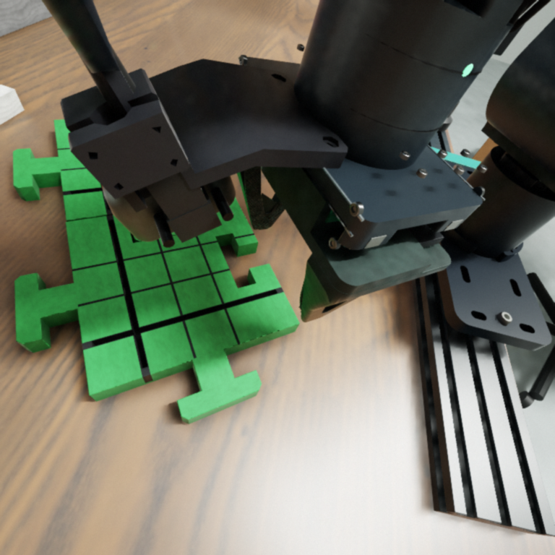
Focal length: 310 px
- How much distance separates the camera from the puzzle mat at pixel (169, 302)? No need to be exact.
- 20 centimetres
- Identify whichever of point (282, 426) and point (256, 103) lies farther from the camera.
- Point (282, 426)
- Say the depth of point (98, 201). No need to be exact.
- 24 centimetres
- What distance is point (503, 49) from the camera at? No need to be exact.
- 10 centimetres
- Depth estimate for point (143, 137), please. No need to be exact.
- 6 centimetres
